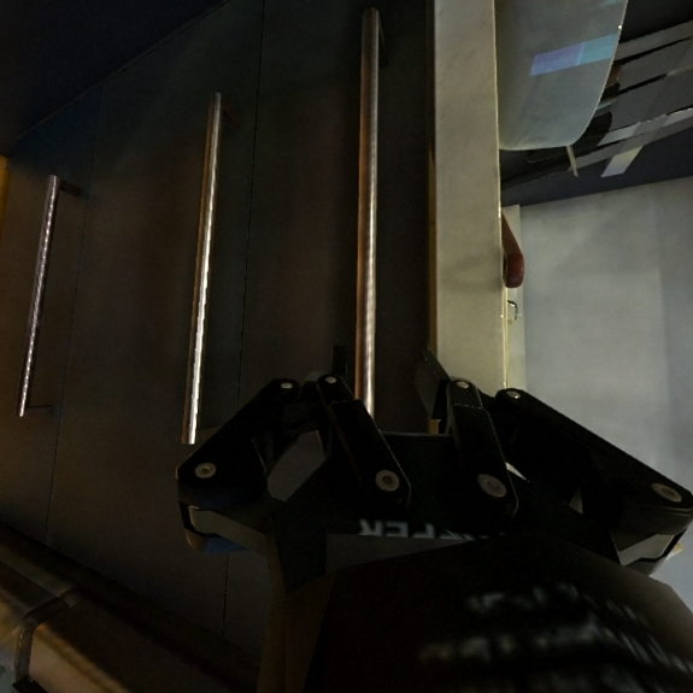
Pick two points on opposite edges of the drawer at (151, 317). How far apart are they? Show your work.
Real size ≈ 65.5 cm
Edge pixels: (134, 591), (169, 41)
Size in the image = sqrt((169 - 134)^2 + (591 - 41)^2) = 551 px
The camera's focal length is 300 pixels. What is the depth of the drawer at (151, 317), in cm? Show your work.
Distance = focal length * real size / size in the image = 300 * 65.5 / 551 = 35.7 cm
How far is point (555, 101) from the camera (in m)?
0.218
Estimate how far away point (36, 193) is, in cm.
50.7
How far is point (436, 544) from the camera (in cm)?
6.4
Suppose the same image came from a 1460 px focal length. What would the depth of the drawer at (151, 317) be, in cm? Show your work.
Distance = focal length * real size / size in the image = 1460 * 65.5 / 551 = 173.6 cm
